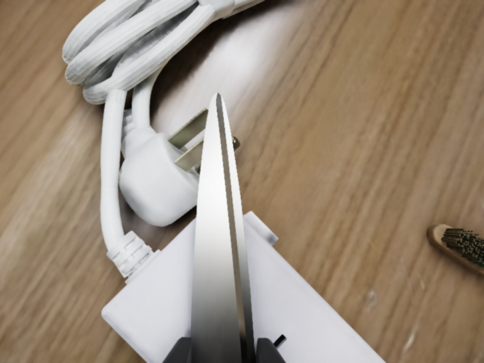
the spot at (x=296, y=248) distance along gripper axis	6.5 centimetres
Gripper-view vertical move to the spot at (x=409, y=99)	up
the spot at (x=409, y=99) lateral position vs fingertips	right 8.3 centimetres
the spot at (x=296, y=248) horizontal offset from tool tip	right 3.0 centimetres
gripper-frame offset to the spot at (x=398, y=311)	right 7.3 centimetres, down 3.4 centimetres and forward 5.5 centimetres
